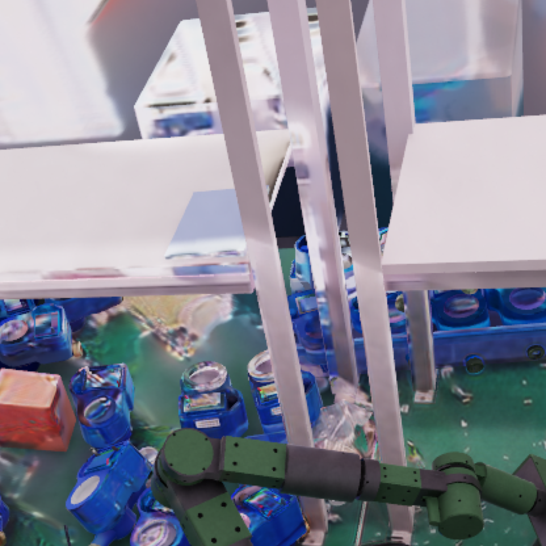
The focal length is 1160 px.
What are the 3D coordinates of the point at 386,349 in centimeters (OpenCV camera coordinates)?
(14.9, 10.2, 155.0)

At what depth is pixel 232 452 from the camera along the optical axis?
1.343 metres

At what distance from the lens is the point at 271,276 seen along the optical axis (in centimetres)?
150.8

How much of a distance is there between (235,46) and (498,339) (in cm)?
85.9

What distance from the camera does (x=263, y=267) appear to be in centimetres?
150.2

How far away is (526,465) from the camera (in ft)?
5.010

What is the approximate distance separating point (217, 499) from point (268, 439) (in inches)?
20.67

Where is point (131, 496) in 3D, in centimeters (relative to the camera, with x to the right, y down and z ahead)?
(-22.7, 36.0, 184.1)

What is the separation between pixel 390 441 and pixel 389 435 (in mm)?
13

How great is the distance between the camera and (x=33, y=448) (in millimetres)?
2048

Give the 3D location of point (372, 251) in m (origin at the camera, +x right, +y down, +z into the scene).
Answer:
(0.121, -0.025, 1.465)

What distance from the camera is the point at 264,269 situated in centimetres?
150.4

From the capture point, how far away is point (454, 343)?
200.3cm

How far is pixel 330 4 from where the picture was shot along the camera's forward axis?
1294mm

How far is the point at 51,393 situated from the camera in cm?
200.1
